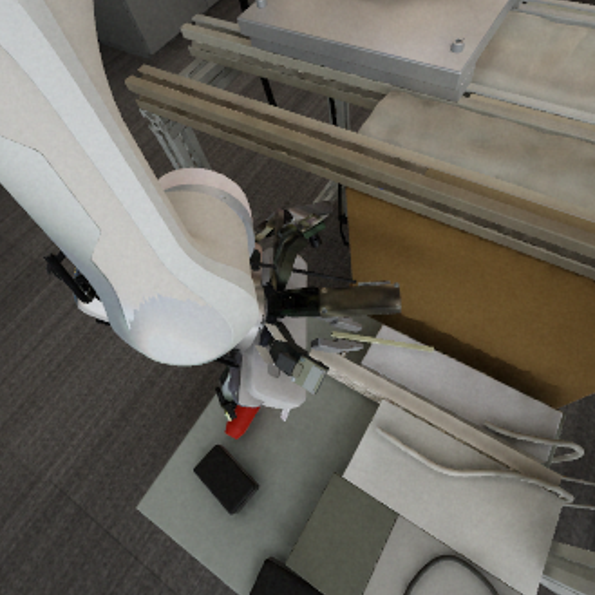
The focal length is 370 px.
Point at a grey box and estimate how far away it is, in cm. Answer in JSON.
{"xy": [339, 530], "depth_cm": 47.1}
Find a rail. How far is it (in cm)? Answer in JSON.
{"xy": [509, 456], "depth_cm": 49.0}
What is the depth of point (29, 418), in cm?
110.5
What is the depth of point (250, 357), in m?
0.421
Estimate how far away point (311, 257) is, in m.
1.275
